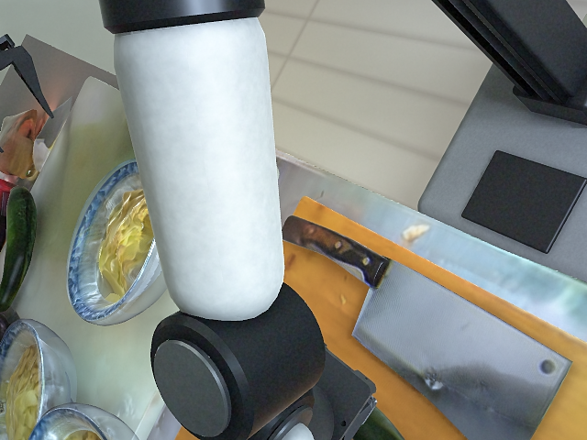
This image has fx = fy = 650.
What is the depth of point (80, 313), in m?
0.829
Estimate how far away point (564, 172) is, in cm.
117.0
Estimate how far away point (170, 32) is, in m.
0.234
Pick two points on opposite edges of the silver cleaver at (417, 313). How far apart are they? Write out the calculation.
Real span ≈ 8.3 cm
Edge pixels: (387, 365), (436, 282)
Apparent span = √((436 − 387)² + (365 − 282)²) = 96 px
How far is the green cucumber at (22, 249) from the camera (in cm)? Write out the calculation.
Real span ≈ 4.4 cm
Edge pixels: (5, 248), (32, 251)
Apparent span = √((32 − 5)² + (251 − 248)²) = 27 px
Distance from the camera = focal length × real span ÷ apparent span = 650 × 4.4 ÷ 27 = 105.9 cm
